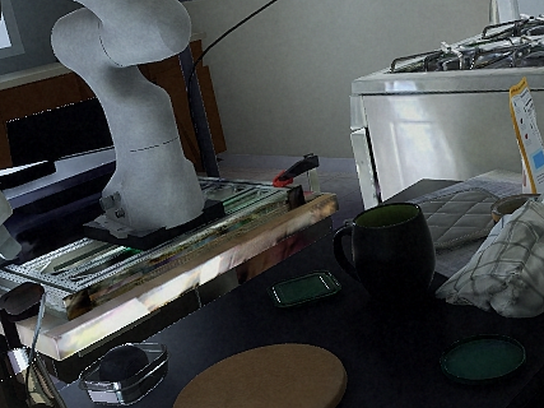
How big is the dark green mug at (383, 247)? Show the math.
Real span ≈ 13.0 cm
Endpoints: (370, 207), (402, 303)
Span in the image = √((402 - 370)² + (303 - 207)²) = 101 px
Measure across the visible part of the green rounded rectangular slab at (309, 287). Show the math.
Real span ≈ 9.2 cm
Endpoints: (271, 298), (336, 280)
Span in the image = √((336 - 271)² + (298 - 280)²) = 67 px
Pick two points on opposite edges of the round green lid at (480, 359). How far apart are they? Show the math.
Real span ≈ 9.0 cm
Endpoints: (440, 359), (526, 359)
Span in the image = 526 - 440 = 86 px
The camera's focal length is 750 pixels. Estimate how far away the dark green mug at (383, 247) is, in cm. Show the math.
Distance = focal length · real span / span in the image = 750 · 13.0 / 101 = 96.5 cm
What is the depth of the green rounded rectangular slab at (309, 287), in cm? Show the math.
Distance = focal length · real span / span in the image = 750 · 9.2 / 67 = 103.0 cm
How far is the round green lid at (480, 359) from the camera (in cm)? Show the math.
Distance = focal length · real span / span in the image = 750 · 9.0 / 86 = 78.5 cm
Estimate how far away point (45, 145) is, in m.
1.615
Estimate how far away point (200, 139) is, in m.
1.711
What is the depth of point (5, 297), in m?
1.130
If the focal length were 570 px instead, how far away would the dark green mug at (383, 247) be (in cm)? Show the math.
Distance = focal length · real span / span in the image = 570 · 13.0 / 101 = 73.4 cm
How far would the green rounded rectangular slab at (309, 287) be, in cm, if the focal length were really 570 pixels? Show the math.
Distance = focal length · real span / span in the image = 570 · 9.2 / 67 = 78.3 cm
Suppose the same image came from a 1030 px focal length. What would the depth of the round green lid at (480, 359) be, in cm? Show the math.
Distance = focal length · real span / span in the image = 1030 · 9.0 / 86 = 107.8 cm
